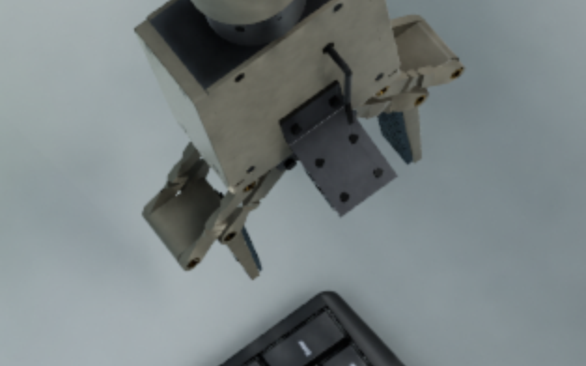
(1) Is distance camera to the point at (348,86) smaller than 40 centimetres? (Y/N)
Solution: N
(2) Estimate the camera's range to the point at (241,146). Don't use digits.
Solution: Seventy-nine centimetres
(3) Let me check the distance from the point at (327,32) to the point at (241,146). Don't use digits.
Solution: Six centimetres
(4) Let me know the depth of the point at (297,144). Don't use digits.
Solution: Eighty-one centimetres
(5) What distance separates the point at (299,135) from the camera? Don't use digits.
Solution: Eighty-one centimetres
